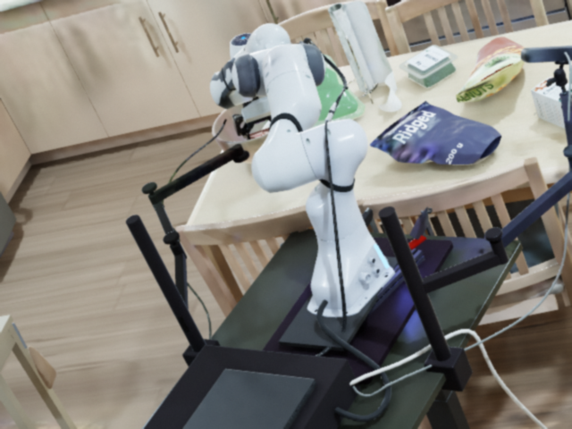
If I'm looking through this camera, how far away is the dark blue chips bag located at [432, 143]?
A. 3.35 m
B. 5.65 m
Answer: A
Is the paper towel roll located at [349, 19] more than 7.7 m from where the picture was taken?
A. Yes
B. No
Answer: B
how far is it the clear plastic container located at [436, 62] to the dark blue chips bag located at [432, 143]
A. 0.94 m
B. 1.93 m
C. 0.46 m
Answer: C
The spot at [437, 133] or the spot at [313, 350]: which one is farther away from the camera?
A. the spot at [437, 133]
B. the spot at [313, 350]
Answer: A
Tell me how far into the scene the spot at [202, 237] sits, measured from the camera.
A. 1.30 m
B. 0.81 m
C. 3.37 m
D. 2.10 m
Answer: C
What distance is the clear plastic container located at [436, 62] from the camera at?
A. 3.73 m
B. 10.81 m
C. 6.35 m
D. 2.20 m
Answer: A
From the camera's point of view, how much farther is the spot at [545, 106] than the spot at [200, 359]?
A. 0.15 m
B. 0.26 m
C. 0.48 m
Answer: C
